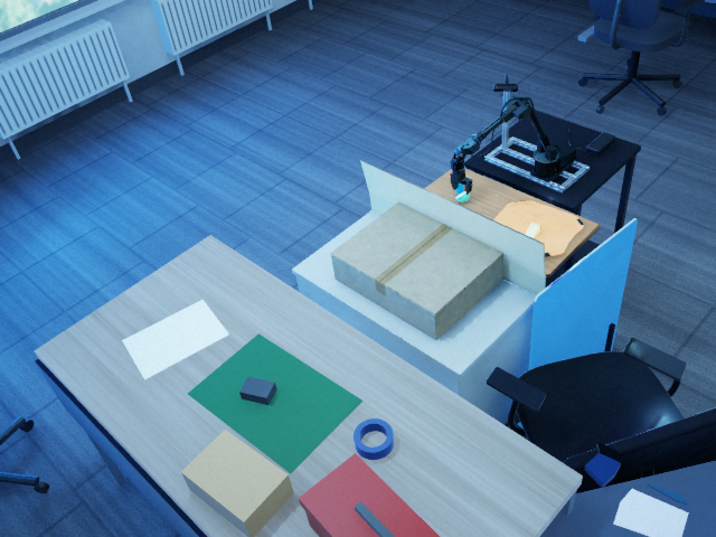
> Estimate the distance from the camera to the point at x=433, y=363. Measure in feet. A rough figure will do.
8 ft.
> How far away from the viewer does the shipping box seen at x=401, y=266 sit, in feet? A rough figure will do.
8 ft.
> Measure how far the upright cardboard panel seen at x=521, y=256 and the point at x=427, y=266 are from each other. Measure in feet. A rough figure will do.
1 ft.
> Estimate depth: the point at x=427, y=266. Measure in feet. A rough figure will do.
8 ft.
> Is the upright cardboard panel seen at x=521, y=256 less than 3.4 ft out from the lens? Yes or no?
No.
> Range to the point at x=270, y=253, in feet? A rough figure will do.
13 ft.
